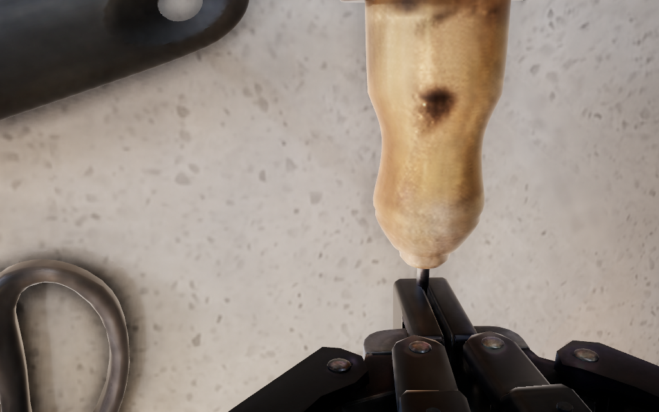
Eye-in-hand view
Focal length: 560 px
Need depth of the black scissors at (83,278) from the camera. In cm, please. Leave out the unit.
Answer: 16.4
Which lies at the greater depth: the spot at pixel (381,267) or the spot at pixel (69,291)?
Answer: spot at pixel (381,267)
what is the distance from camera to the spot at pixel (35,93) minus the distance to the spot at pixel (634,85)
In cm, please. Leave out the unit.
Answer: -7.5
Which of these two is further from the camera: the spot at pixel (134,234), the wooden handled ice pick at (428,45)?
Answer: spot at pixel (134,234)
